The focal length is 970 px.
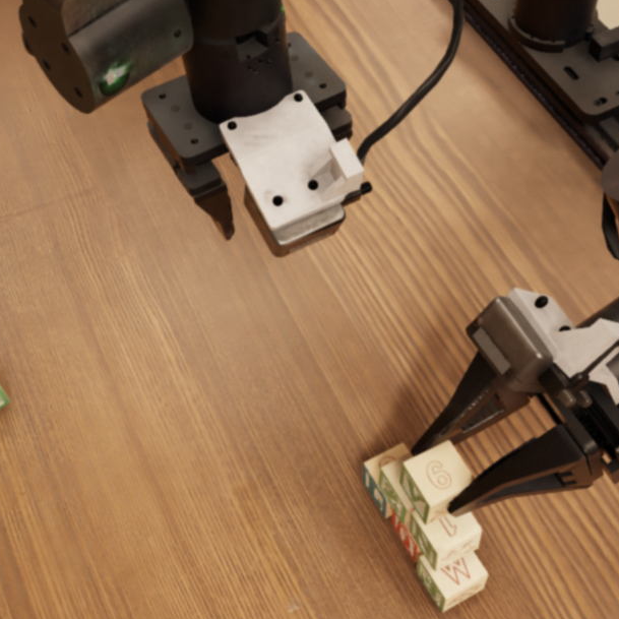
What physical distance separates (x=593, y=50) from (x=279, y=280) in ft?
1.005

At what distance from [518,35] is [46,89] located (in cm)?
40.0

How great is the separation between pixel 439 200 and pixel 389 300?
0.101 metres

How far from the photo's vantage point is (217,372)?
26.89 inches

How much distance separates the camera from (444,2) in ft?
2.895

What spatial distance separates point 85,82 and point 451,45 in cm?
17.5

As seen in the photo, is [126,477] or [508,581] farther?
[126,477]

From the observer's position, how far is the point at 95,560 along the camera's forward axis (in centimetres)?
61.1

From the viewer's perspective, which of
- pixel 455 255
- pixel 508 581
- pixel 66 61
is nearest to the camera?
pixel 66 61

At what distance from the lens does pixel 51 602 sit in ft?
1.961

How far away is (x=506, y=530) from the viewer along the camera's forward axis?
2.006ft

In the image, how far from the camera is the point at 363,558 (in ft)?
1.985

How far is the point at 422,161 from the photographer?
30.77 inches

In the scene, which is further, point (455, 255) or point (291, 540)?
point (455, 255)

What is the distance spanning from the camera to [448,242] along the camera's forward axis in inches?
28.99

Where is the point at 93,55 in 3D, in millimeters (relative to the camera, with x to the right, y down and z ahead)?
(-95, -111, 428)

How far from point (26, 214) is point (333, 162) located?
362 mm

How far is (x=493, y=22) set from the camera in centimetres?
81.0

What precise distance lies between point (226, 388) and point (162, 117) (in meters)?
0.212

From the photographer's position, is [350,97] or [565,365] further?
[350,97]

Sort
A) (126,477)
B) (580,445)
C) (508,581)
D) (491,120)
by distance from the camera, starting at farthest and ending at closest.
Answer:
(491,120), (126,477), (508,581), (580,445)

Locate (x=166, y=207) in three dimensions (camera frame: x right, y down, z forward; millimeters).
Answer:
(-113, -80, 767)

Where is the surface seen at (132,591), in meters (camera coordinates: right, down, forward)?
(-0.110, 0.175, 0.599)
